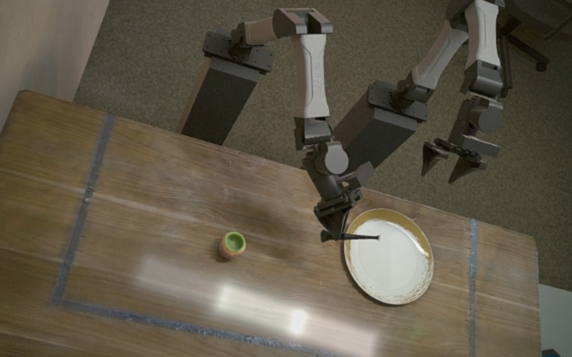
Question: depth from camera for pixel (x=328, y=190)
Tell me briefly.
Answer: From the viewpoint of this photo, pixel (x=328, y=190) is 1.44 m away.

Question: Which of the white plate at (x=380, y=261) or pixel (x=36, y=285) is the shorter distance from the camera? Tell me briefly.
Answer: Weighing the white plate at (x=380, y=261) against pixel (x=36, y=285) for camera distance, the nearer is pixel (x=36, y=285).

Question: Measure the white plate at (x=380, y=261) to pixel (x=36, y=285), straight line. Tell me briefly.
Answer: From the white plate at (x=380, y=261) to pixel (x=36, y=285) it is 0.84 m.

